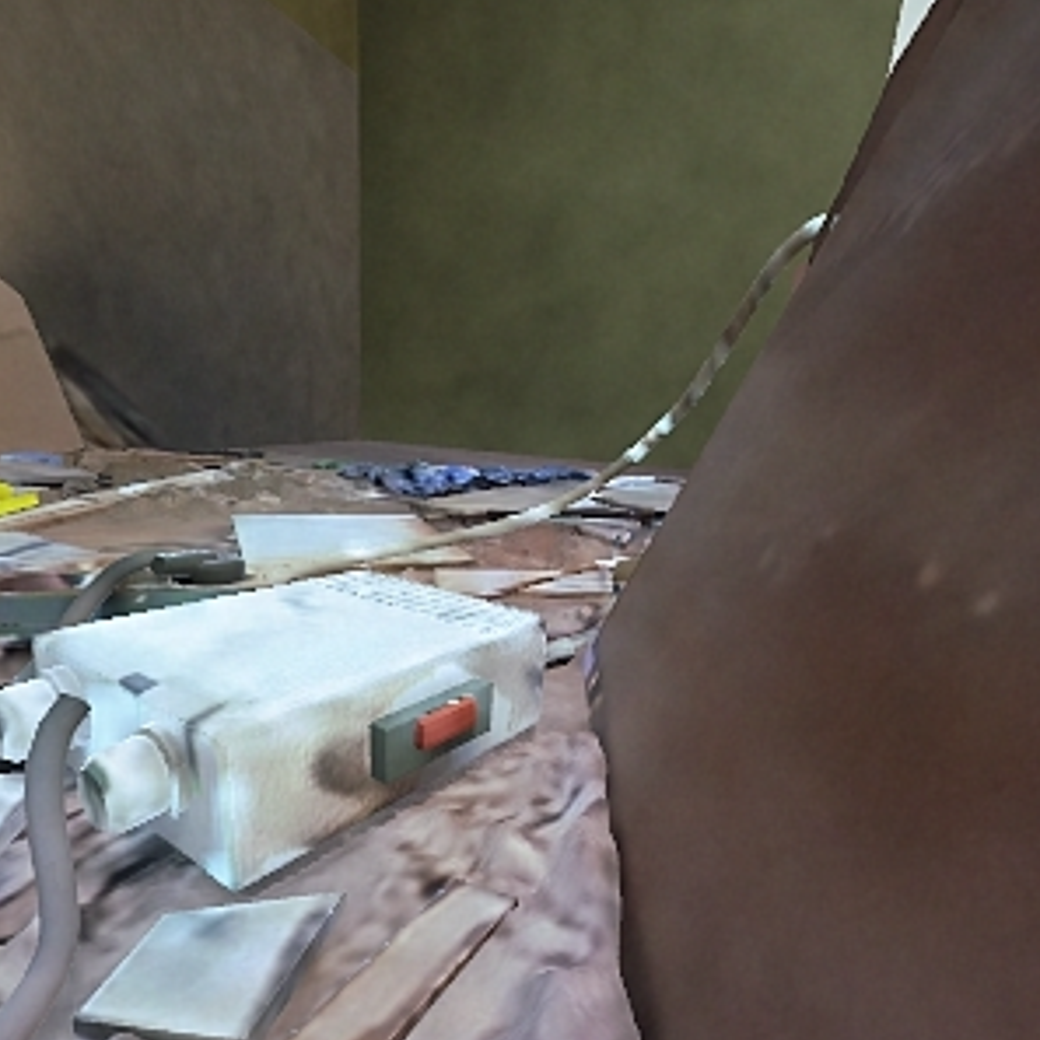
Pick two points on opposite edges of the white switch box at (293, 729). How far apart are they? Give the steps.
Actual size ≈ 17.3 cm
Opposite edges: (77, 773), (542, 680)
Size in pixels = sqrt((542 - 77)^2 + (773 - 680)^2) = 474 px
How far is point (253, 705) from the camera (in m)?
0.209
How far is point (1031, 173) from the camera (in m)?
0.178
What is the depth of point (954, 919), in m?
0.099
